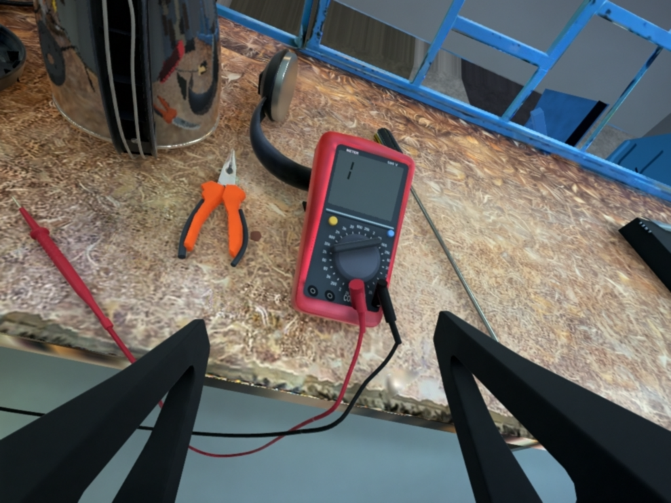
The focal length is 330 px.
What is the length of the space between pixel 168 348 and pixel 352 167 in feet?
0.807

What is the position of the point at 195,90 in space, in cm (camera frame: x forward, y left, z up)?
(33.0, 13.9, 16.0)

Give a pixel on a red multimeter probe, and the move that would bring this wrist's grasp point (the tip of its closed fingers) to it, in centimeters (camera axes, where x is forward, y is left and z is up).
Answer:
[42,234], offset (14.2, 22.2, 4.0)

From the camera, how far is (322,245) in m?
0.282

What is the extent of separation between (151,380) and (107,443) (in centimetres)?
1.6

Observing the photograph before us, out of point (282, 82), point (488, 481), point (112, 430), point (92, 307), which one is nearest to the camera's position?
point (112, 430)

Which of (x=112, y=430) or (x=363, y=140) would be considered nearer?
(x=112, y=430)

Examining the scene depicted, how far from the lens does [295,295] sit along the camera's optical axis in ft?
0.886

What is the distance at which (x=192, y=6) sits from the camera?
285mm

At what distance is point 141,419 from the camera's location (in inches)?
2.88

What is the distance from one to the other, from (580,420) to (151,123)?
0.327 meters

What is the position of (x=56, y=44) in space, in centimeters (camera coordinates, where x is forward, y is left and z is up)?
(27.8, 23.4, 17.3)

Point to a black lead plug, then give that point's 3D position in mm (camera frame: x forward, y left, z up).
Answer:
(377, 300), at (279, -36, -41)

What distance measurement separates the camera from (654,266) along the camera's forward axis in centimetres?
59.8

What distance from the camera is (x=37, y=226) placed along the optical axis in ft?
0.855

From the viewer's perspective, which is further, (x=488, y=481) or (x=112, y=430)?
(x=488, y=481)

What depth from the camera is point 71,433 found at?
0.187 feet

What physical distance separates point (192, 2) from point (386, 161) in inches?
8.50

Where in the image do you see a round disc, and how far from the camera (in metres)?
[281, 70], 0.411 metres

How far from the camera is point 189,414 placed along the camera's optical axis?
0.098 metres

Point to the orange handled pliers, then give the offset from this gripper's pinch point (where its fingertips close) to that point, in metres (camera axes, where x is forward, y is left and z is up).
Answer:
(233,198), offset (0.228, 0.101, 0.081)
